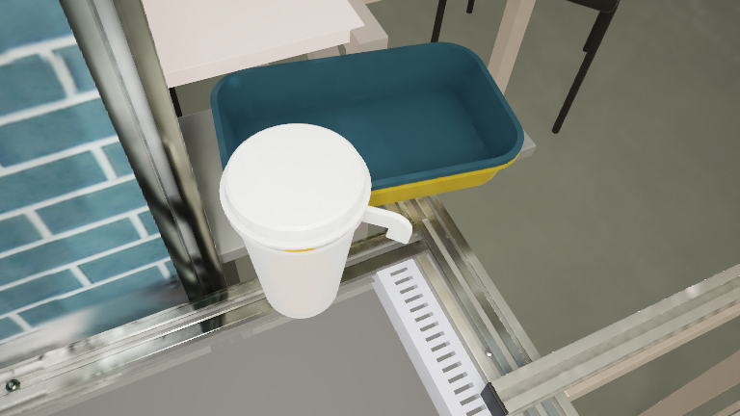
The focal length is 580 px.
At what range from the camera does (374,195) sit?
1.965 feet

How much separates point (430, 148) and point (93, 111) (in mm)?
392

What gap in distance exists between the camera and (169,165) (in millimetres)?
438

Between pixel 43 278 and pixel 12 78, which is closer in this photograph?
pixel 12 78

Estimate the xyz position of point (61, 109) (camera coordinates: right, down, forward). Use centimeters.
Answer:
(-19.2, -6.2, 36.1)

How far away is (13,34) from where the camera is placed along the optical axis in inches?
12.32

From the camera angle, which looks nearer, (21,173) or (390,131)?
(21,173)

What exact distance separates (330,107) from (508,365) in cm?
36.3

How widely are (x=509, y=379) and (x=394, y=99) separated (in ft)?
1.22

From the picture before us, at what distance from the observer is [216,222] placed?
2.011 feet

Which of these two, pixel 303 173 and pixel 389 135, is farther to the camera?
pixel 389 135

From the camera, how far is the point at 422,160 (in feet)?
2.18

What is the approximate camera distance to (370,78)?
27.77 inches

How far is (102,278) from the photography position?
20.18 inches

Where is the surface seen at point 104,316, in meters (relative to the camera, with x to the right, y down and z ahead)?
(-0.257, 0.105, 0.562)

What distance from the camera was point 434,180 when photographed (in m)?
0.59

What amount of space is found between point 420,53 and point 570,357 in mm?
388
